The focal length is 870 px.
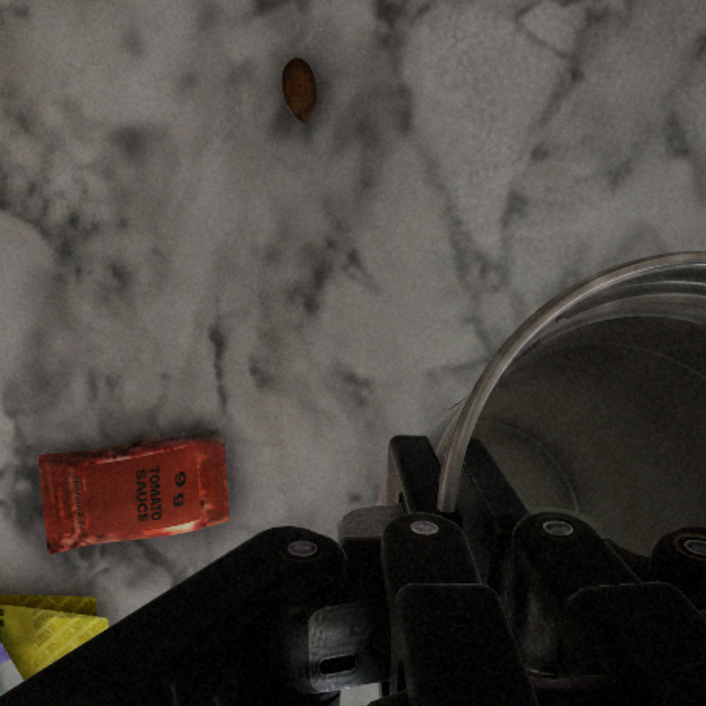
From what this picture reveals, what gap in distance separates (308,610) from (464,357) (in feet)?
0.62

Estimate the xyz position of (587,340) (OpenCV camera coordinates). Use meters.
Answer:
(0.049, -0.002, 0.188)

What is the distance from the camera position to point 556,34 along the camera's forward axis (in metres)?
0.28

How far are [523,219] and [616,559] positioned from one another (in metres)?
0.19

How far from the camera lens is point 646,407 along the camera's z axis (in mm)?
219

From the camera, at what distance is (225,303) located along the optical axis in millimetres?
297

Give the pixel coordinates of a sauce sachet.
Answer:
[183, 474]

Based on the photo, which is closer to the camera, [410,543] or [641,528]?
[410,543]

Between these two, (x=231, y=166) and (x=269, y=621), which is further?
(x=231, y=166)

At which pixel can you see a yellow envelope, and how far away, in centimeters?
(61, 602), 31.4 centimeters

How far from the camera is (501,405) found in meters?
0.25

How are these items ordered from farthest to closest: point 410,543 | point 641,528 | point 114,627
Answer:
point 641,528, point 410,543, point 114,627

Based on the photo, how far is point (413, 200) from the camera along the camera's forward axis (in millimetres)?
291

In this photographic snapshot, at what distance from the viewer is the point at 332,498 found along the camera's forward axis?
30.7 centimetres

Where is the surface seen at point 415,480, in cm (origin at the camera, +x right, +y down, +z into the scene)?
(1.0, 2.2, 14.7)

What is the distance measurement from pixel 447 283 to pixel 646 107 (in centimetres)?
8.0

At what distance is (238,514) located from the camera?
1.012ft

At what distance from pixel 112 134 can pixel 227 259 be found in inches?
2.19

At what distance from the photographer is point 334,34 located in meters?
0.28
